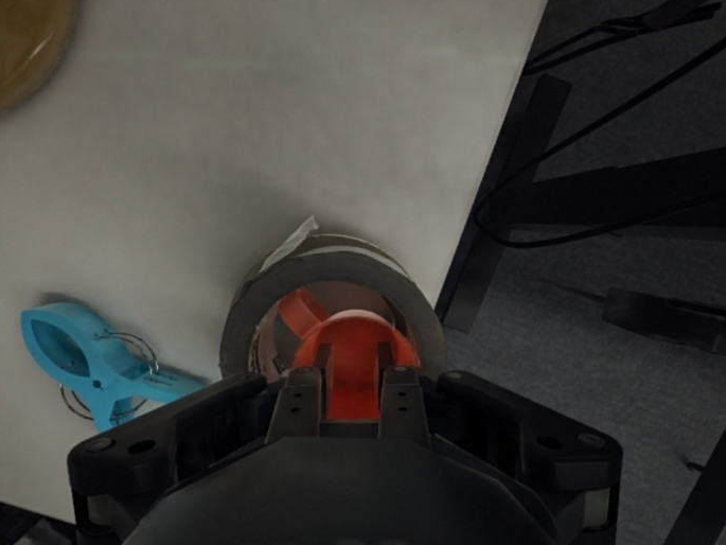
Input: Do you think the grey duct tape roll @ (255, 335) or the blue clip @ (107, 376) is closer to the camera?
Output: grey duct tape roll
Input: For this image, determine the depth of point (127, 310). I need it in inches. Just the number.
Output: 9.6
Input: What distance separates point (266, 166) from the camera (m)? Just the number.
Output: 0.233
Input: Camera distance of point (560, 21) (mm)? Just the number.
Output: 909
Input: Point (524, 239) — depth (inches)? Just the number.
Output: 38.2
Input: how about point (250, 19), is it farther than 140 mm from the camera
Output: Yes
